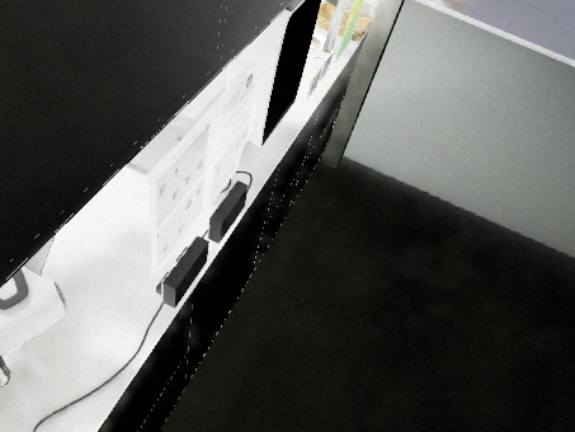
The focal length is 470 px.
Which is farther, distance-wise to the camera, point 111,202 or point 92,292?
point 111,202

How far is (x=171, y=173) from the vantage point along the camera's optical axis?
2.532 ft

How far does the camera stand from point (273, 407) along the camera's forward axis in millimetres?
1988

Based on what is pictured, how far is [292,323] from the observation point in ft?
7.42

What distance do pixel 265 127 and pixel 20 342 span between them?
2.464ft

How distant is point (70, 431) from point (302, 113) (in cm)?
131.4

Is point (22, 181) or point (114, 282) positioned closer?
point (22, 181)

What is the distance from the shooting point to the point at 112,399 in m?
1.04

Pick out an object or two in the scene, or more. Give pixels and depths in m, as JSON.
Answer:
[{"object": "notice", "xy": [239, 99], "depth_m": 0.935}]

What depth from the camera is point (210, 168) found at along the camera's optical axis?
94.8 centimetres

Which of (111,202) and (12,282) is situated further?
(111,202)

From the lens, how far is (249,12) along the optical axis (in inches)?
31.03

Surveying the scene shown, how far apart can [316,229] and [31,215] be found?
7.350 ft

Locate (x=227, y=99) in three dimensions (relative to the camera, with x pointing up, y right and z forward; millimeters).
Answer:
(214, -111, 874)

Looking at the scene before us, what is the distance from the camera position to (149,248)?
51.60 inches

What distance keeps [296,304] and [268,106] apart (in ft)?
4.48

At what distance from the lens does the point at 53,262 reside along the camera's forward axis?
1225 mm

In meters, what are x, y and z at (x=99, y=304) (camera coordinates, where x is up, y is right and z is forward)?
(-0.222, -0.474, 1.177)
